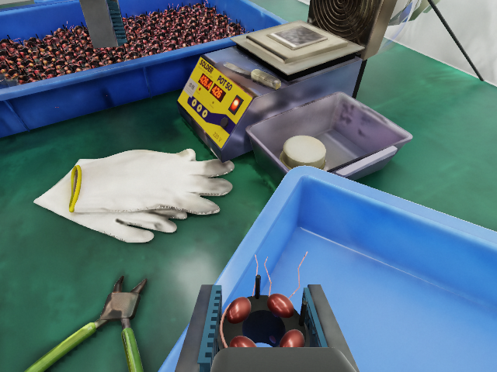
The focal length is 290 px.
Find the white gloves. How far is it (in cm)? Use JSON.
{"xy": [93, 195], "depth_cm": 33.3}
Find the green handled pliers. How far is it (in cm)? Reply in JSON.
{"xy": [114, 304], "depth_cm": 25.9}
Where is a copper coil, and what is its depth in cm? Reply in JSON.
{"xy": [275, 318], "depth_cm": 11.9}
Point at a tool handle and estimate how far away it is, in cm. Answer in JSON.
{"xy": [273, 84], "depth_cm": 34.5}
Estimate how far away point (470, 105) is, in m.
0.489
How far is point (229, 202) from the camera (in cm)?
34.8
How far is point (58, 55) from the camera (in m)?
0.562
